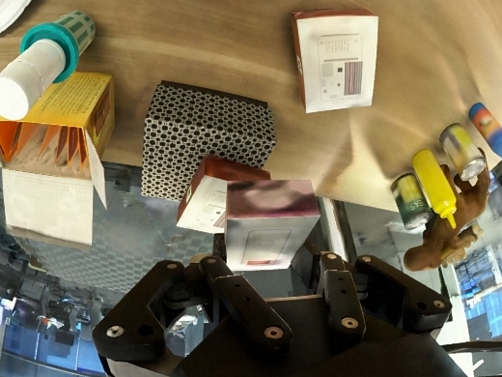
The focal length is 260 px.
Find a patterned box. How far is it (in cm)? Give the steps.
Position in the image: (220, 119)
Edge pixels: (144, 139), (269, 156)
Apparent span = sqrt((269 - 144)^2 + (156 - 139)^2) = 126 px
True span: about 11.0 cm
Depth = focal length * true span / apparent span = 260 * 11.0 / 126 = 22.7 cm
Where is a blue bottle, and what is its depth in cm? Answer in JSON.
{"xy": [501, 145], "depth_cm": 17.3}
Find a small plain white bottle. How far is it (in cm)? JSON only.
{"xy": [53, 58], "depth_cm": 13.3}
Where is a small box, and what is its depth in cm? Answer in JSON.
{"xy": [252, 234], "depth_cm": 13.4}
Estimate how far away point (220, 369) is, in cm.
6.1
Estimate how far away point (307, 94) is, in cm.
21.1
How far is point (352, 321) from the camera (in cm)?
6.9
